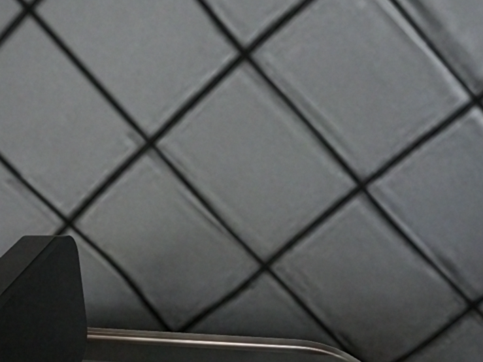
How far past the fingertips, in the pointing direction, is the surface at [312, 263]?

3.5 inches.

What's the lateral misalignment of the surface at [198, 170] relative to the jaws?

Left by 1.4 inches.

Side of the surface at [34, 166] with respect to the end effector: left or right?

Left.

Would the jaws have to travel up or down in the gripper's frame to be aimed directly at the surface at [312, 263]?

Down.

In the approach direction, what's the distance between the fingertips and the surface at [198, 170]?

3.6 inches.

